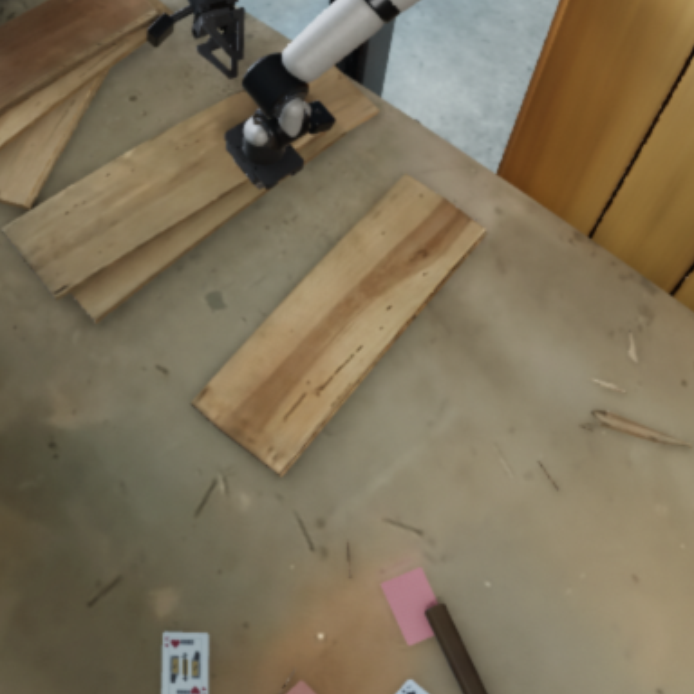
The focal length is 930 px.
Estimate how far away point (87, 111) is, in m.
1.400
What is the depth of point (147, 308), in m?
1.262
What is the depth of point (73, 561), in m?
1.095
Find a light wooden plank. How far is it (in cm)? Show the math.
Position in the image: (329, 340)
Edges: (298, 284), (383, 355)
Apparent span = sqrt((383 - 298)^2 + (355 - 284)^2) = 111 px
Real span ≈ 15.7 cm
Distance from the camera = focal length * real span / apparent span = 930 * 15.7 / 111 = 131.5 cm
